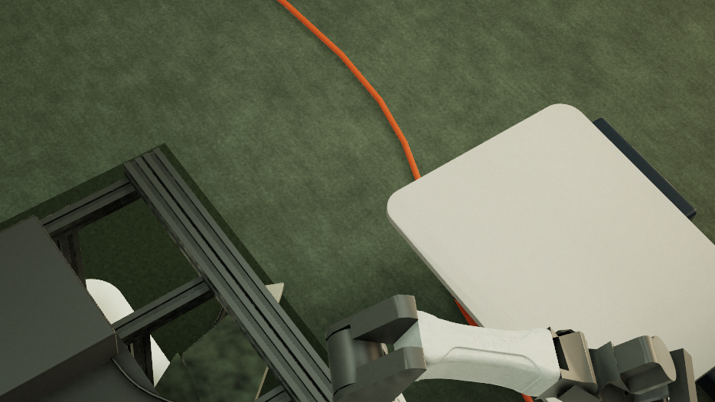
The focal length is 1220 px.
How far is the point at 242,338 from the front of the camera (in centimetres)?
211.0

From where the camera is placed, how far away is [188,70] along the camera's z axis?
3.11m

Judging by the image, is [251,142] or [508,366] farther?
[251,142]

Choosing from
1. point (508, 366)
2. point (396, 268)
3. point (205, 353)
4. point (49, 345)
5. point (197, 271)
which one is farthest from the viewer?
point (396, 268)

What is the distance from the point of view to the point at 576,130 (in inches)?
98.46

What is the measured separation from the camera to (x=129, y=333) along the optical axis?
1.80m

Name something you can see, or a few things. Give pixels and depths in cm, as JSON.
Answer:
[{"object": "cable", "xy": [145, 390], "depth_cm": 173.3}]

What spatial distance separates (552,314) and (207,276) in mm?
723

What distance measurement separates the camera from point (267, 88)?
10.177 feet

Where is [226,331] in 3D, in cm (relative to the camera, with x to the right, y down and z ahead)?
(-22.7, 22.8, 211.4)

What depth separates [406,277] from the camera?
282.3 centimetres

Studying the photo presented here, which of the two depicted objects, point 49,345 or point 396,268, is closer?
point 49,345

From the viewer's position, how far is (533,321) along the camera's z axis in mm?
2231

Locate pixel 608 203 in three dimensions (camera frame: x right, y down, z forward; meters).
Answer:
(0.495, 0.005, 2.403)

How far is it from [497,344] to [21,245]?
0.78m

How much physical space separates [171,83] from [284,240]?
54.5 cm

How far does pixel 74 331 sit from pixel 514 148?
1.08 m

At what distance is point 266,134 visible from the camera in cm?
301.8
